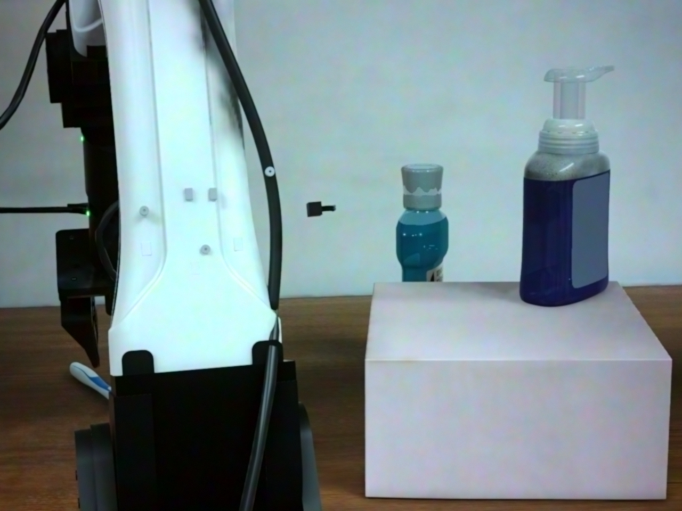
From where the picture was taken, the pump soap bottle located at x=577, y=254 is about 82 centimetres away.
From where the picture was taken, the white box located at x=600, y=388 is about 71 centimetres away.
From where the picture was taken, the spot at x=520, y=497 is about 73 centimetres away.
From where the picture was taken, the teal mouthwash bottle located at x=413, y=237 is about 92 centimetres away.
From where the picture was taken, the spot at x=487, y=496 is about 73 centimetres away.
